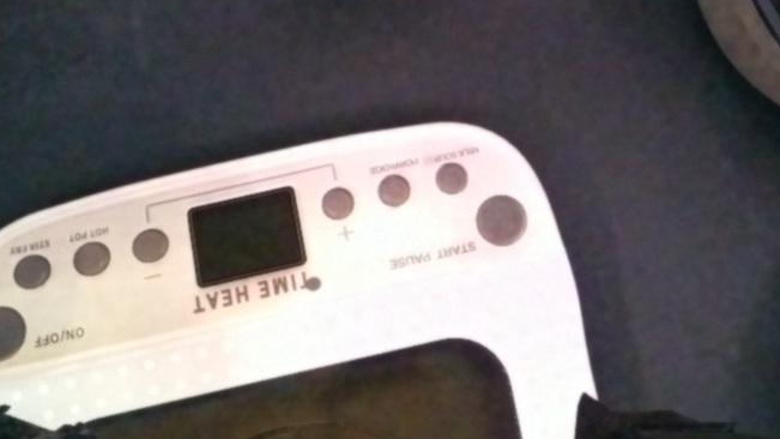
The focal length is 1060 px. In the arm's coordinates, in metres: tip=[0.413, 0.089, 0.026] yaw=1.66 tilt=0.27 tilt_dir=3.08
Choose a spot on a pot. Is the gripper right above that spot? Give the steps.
Pot: at (742, 26)
Where the gripper would land: (350, 336)
Gap right in the image ≈ 0.096 m
Gap up in the image ≈ 0.077 m
Image right, in the arm's axes = (cos(yaw), sin(yaw)) = (cos(1.66), sin(1.66)) = (-0.089, 0.996)
Image up, in the arm's axes = (-sin(yaw), cos(yaw)) = (-0.996, -0.089)
Move = gap right × image right + gap up × image up = 0.096 × (-0.089, 0.996) + 0.077 × (-0.996, -0.089) = (-0.085, 0.089) m
New position = tip + move = (0.413, 0.089) + (-0.085, 0.089) = (0.328, 0.178) m
Distance to move = √((-0.085)² + 0.089²) = 0.123 m
Lined up (within 0.02 m)? 0.123 ≥ 0.02, so no
